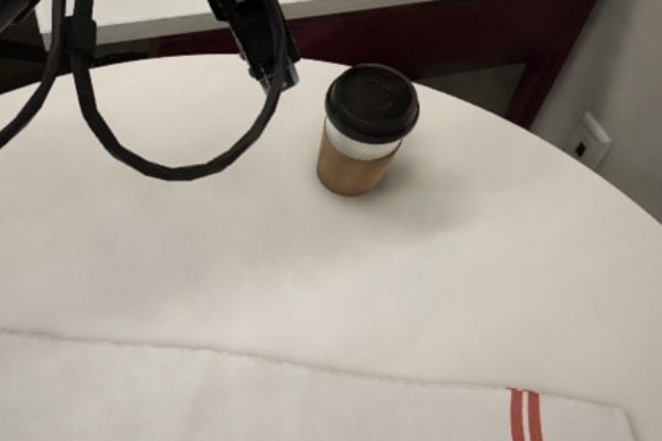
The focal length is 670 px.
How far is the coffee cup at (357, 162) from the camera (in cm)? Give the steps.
Physical size ≈ 6.3 cm
Opposite edges: (319, 151), (385, 171)
Size in pixels = √((385 - 319)² + (171 - 151)²) = 69 px
Distance = focal length × physical size / size in pixels = 670 × 6.3 / 69 = 61.2 cm
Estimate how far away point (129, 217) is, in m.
0.574
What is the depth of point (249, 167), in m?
0.622
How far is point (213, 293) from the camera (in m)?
0.542
